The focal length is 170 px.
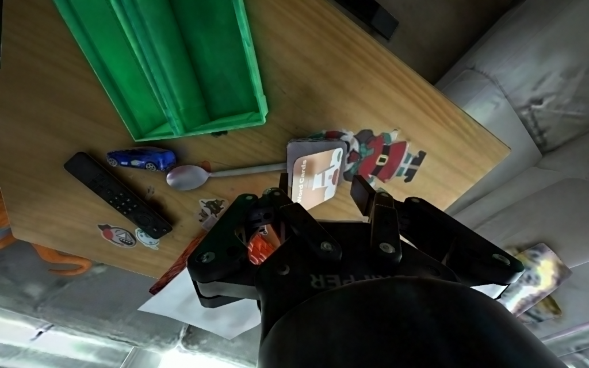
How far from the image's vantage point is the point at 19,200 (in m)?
0.260

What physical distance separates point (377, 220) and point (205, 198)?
247mm

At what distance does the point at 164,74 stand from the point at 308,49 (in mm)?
136

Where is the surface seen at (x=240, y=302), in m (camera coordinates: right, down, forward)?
(-0.072, 0.158, 0.230)

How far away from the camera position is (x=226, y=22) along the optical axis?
0.545 feet

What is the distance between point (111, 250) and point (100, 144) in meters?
0.208

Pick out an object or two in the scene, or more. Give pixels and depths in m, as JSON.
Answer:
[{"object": "black remote", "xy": [120, 194], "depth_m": 0.242}, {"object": "orange toy", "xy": [54, 257], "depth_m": 0.679}, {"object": "silver spoon", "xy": [195, 179], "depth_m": 0.241}, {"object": "card", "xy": [319, 172], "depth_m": 0.166}]

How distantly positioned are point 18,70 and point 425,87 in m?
0.443

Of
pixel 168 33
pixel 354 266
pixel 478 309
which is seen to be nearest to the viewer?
pixel 478 309

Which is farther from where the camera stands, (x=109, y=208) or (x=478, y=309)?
(x=109, y=208)

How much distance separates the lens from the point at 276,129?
0.215 m

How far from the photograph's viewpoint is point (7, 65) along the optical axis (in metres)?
0.183

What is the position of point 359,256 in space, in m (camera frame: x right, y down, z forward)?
(0.029, 0.032, 0.076)

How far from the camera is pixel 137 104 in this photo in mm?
187

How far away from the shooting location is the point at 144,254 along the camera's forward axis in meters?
0.315

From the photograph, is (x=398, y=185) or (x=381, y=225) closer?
(x=381, y=225)

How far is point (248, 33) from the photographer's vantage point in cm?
13.8

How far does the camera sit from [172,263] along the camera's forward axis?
32.7cm
